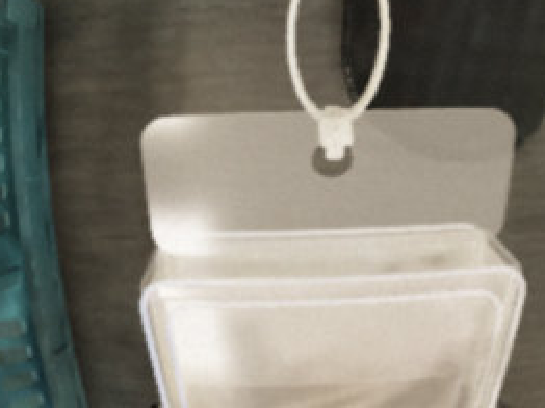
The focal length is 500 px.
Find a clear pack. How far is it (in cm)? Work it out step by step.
Location: (381, 400)
Opposite edges: (153, 241), (496, 241)
Size in the image = 496 - 153 = 343 px
Actual size ≈ 5.5 cm
Depth = focal length × actual size / size in the image = 500 × 5.5 / 343 = 8.0 cm
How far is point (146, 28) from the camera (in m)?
0.163
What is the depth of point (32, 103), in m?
0.158
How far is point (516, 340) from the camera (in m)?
0.167
